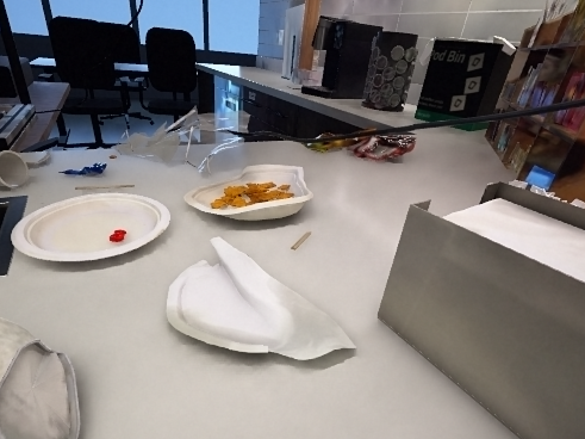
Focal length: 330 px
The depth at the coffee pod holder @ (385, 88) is 141.5 cm.
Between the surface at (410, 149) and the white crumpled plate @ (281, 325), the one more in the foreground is the white crumpled plate @ (281, 325).
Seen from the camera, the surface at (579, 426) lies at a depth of 17.6 cm.
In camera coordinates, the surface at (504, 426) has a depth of 21.2 cm.
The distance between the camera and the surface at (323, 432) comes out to 19.7 cm.
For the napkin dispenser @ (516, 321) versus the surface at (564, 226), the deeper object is the surface at (564, 226).
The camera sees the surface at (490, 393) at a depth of 21.5 cm.
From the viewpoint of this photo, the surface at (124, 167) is 56.0 cm away.
